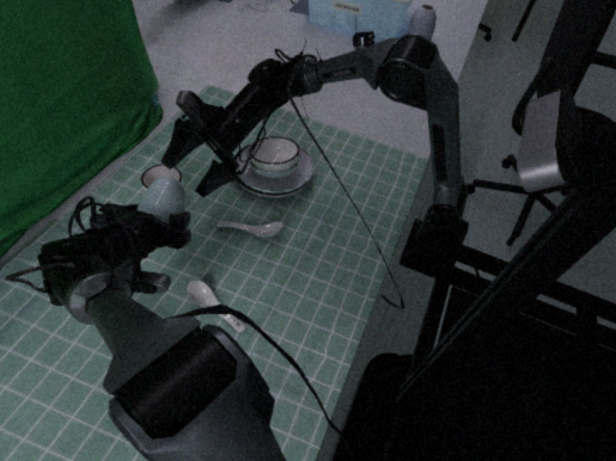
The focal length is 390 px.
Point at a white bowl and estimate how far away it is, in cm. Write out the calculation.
Location: (272, 148)
Edge pixels: (248, 154), (300, 154)
Size in the image = 300 - 248 = 52 px
Actual size: about 11.3 cm
Distance from the camera = focal length * actual size / size in the image = 390 * 11.3 / 52 = 84.8 cm
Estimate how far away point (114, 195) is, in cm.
82.2
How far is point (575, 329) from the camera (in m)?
0.84
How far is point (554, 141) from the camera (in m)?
0.24
